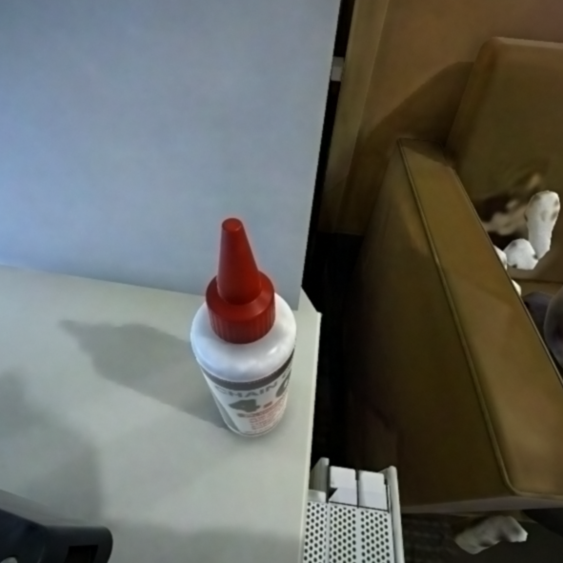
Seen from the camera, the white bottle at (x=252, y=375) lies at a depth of 10.6cm.
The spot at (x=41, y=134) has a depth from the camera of 15.3cm.
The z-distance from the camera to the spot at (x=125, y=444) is 17.8cm.
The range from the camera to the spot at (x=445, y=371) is 36.1cm.
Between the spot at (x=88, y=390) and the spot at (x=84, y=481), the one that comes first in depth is the spot at (x=84, y=481).
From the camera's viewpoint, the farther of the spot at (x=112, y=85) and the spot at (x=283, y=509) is the spot at (x=283, y=509).
